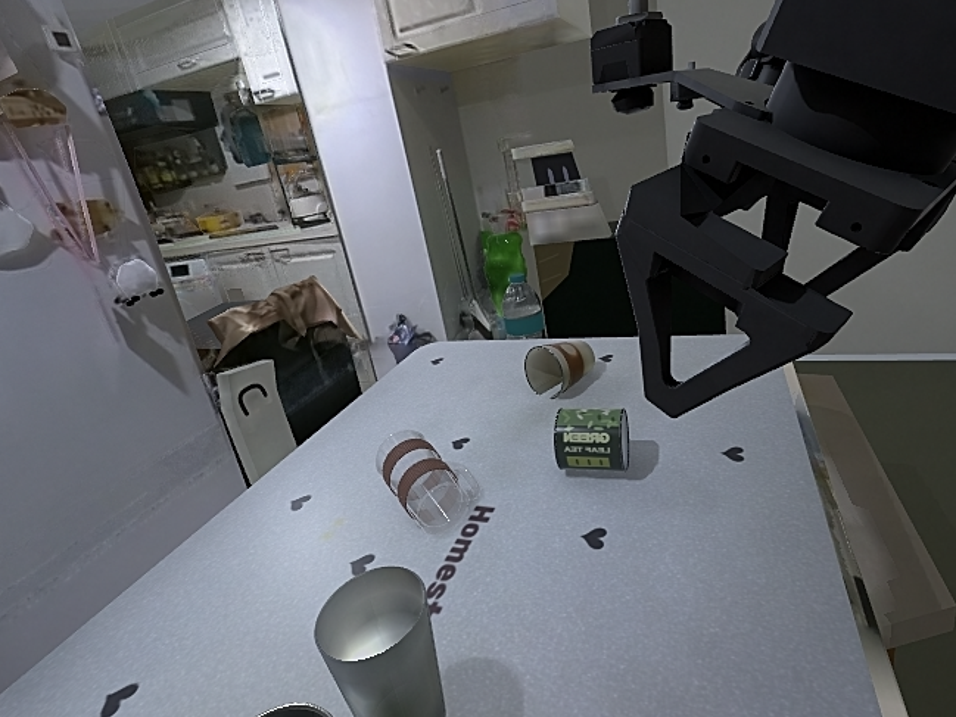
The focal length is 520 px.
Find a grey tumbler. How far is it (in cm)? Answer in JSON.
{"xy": [383, 632], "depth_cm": 39.1}
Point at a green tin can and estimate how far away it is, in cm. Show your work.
Position in the image: (587, 442)
Endpoints: (591, 409), (591, 470)
Apparent size = 470 - 409 = 61 px
True size ≈ 7.0 cm
Distance from the camera = focal length · true size / apparent size = 520 · 7.0 / 61 = 59.7 cm
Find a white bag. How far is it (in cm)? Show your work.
Position in the image: (252, 401)
Endpoints: (229, 429), (285, 414)
Apparent size = √((285 - 229)² + (429 - 414)²) = 58 px
True size ≈ 14.7 cm
Distance from the camera = focal length · true size / apparent size = 520 · 14.7 / 58 = 131.8 cm
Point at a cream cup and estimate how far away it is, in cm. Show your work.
Position in the image: (572, 368)
Endpoints: (525, 375), (595, 363)
Apparent size = √((595 - 525)² + (375 - 363)²) = 71 px
True size ≈ 11.6 cm
Distance from the camera = focal length · true size / apparent size = 520 · 11.6 / 71 = 85.0 cm
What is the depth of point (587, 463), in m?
0.59
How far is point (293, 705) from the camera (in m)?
0.30
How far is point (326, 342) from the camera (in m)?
1.66
